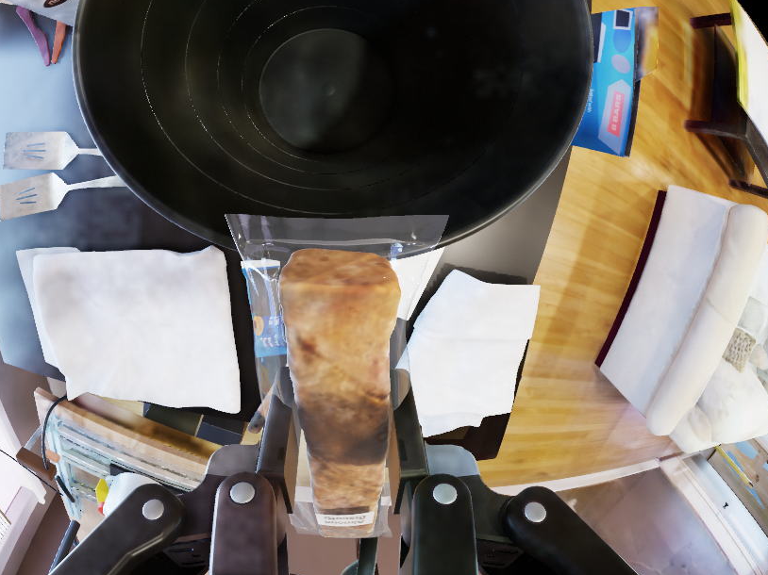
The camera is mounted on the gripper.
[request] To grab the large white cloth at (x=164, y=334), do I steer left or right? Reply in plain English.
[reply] To line up with the large white cloth at (x=164, y=334), the gripper must shift left.
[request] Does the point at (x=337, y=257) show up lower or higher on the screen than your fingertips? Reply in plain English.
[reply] The point at (x=337, y=257) is higher in the photo.
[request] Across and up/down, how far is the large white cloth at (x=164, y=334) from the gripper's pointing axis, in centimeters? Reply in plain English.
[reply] To center the large white cloth at (x=164, y=334) on the tool axis, the gripper moves 26 centimetres left and 18 centimetres down.
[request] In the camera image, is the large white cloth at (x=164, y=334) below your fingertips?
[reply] No.
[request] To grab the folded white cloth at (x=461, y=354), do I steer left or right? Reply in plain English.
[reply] To line up with the folded white cloth at (x=461, y=354), the gripper must shift right.
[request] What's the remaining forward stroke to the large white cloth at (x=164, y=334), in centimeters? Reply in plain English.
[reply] Moving straight along its axis, the tool tip reaches the level of the large white cloth at (x=164, y=334) after 29 centimetres.
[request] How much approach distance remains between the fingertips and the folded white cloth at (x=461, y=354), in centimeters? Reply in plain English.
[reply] Measured along the approach axis, the fingertips are short of the folded white cloth at (x=461, y=354) by 30 centimetres.
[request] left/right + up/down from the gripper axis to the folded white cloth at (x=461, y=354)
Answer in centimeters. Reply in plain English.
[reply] To line the gripper up with the folded white cloth at (x=461, y=354) in its own frame, it should move 17 centimetres right and 22 centimetres down.
